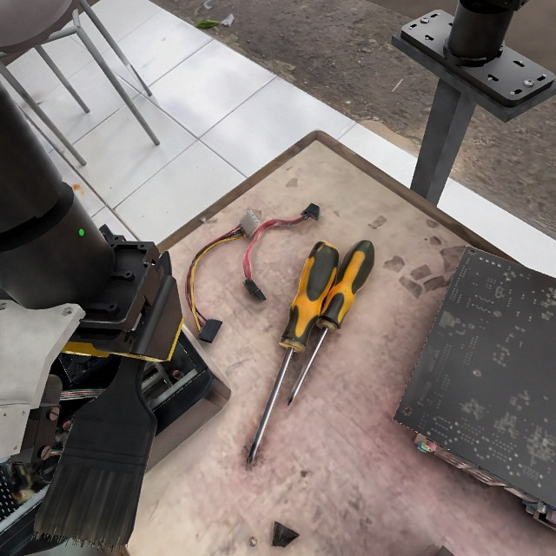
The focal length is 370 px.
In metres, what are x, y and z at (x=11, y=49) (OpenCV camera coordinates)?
(-0.745, -0.641, 1.035)

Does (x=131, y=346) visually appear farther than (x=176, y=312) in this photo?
No

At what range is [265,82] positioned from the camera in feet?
4.773

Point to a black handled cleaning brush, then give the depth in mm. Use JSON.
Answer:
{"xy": [99, 495], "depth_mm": 238}

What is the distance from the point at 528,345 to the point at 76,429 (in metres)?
0.342

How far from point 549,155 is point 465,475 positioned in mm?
1310

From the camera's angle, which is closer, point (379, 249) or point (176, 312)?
point (176, 312)

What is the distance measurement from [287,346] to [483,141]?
128.4 centimetres

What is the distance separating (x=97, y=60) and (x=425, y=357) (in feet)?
4.161

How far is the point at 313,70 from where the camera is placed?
1565 mm

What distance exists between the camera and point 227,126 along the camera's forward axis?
1.394 m

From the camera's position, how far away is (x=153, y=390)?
335 millimetres

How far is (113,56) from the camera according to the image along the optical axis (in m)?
1.720

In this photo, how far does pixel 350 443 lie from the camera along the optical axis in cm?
30.1

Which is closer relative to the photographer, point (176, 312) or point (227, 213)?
point (176, 312)

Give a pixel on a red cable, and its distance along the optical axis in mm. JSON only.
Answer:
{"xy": [250, 287], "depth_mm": 362}

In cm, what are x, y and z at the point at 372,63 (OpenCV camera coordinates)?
(39.1, -88.8, 153.5)

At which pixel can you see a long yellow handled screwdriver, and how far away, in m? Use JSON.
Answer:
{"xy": [294, 340], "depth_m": 0.322}

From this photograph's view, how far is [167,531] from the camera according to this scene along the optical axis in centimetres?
28.9

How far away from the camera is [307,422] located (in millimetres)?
312
